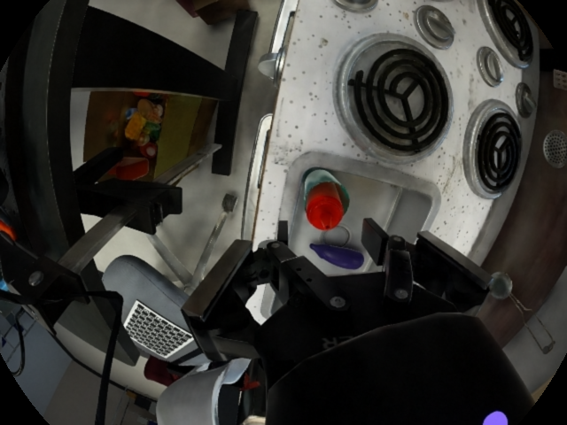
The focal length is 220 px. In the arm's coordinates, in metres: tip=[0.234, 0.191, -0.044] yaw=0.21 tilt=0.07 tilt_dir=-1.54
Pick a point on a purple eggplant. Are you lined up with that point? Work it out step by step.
Purple eggplant: pixel (340, 254)
Where the gripper would land: (320, 211)
Offset right in the image ~ 0.044 m
Offset up in the image ~ -0.102 m
Image right, in the arm's axes = (cos(yaw), sin(yaw)) = (cos(0.21), sin(0.21)) = (0.978, 0.208)
Image up, in the arm's axes = (-sin(yaw), cos(yaw)) = (-0.208, 0.978)
Move = offset right * image right + offset up * image up = 0.044 * (0.978, 0.208) + (-0.102) * (-0.208, 0.978) = (0.064, -0.091) m
Goal = tip + move = (0.234, 0.191) + (0.064, -0.091) = (0.298, 0.100) m
Length of the move = sqrt(0.064**2 + (-0.091)**2) = 0.111 m
Lined up (within 0.02 m)? 0.111 >= 0.02, so no
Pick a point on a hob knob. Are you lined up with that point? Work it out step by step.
Hob knob: pixel (435, 23)
Where the gripper would land: (320, 211)
Offset right in the image ~ 0.125 m
Offset up in the image ~ 0.197 m
Image right, in the arm's axes = (cos(yaw), sin(yaw)) = (cos(0.21), sin(0.21)) = (0.978, 0.208)
Image up, in the arm's axes = (-sin(yaw), cos(yaw)) = (-0.208, 0.978)
Move = offset right * image right + offset up * image up = 0.125 * (0.978, 0.208) + 0.197 * (-0.208, 0.978) = (0.081, 0.219) m
Goal = tip + move = (0.234, 0.191) + (0.081, 0.219) = (0.315, 0.410) m
Length of the move = sqrt(0.081**2 + 0.219**2) = 0.233 m
Lined up (within 0.02 m)? 0.233 >= 0.02, so no
